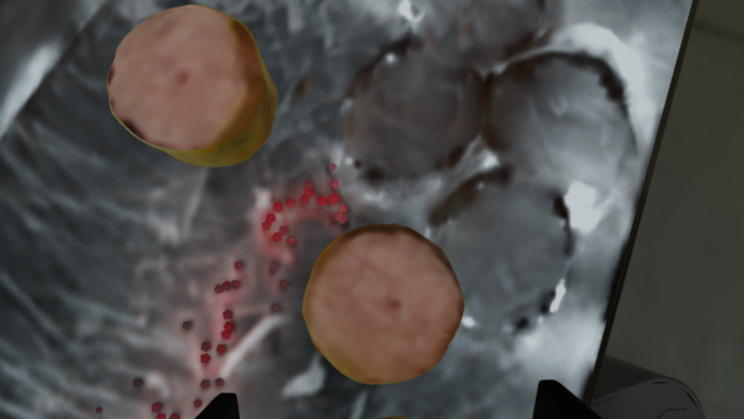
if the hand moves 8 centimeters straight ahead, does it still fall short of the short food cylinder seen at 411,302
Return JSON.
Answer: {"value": false}
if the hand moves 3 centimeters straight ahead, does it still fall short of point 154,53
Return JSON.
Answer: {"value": true}
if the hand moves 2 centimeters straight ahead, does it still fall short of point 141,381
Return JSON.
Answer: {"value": true}
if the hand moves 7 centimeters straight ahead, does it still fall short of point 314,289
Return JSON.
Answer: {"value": false}
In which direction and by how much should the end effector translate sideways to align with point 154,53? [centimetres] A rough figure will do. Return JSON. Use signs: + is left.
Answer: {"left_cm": 5}
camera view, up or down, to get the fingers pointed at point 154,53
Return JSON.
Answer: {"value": "up"}
